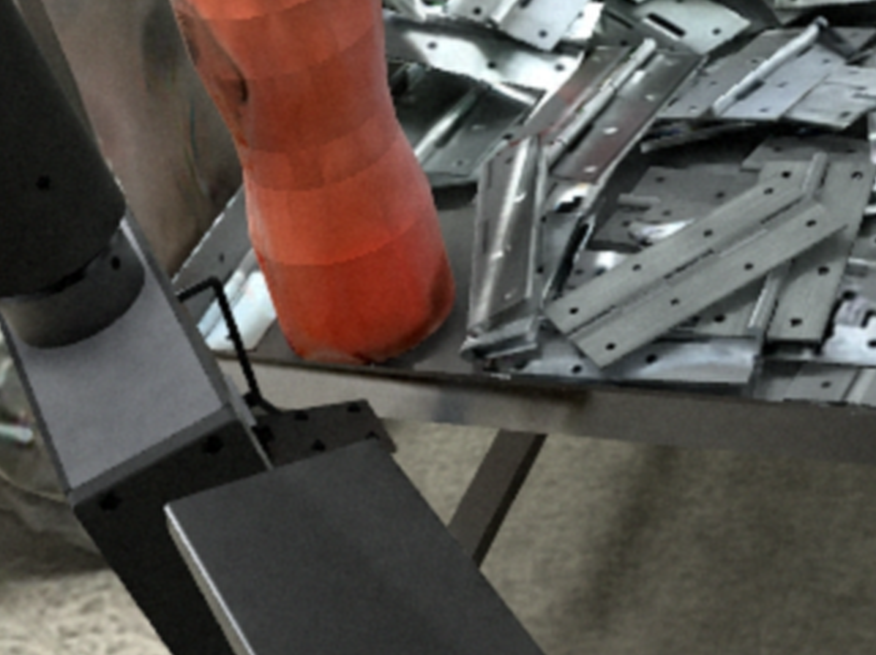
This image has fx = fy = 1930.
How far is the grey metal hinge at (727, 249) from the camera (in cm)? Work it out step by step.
Actual size ~ 13.0 cm
Endpoints: (569, 340), (815, 199)
Size in pixels = sqrt((815 - 569)**2 + (340 - 199)**2) = 284 px
Depth = focal length * actual size / size in pixels = 1930 * 13.0 / 284 = 88.3 cm
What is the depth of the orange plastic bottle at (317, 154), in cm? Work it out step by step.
Actual size ~ 7.4 cm
Endpoints: (243, 180), (400, 127)
Size in pixels = sqrt((400 - 243)**2 + (180 - 127)**2) = 166 px
Depth = focal length * actual size / size in pixels = 1930 * 7.4 / 166 = 86.0 cm
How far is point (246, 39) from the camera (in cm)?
77.9
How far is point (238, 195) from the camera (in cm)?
97.2
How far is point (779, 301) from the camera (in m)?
0.845
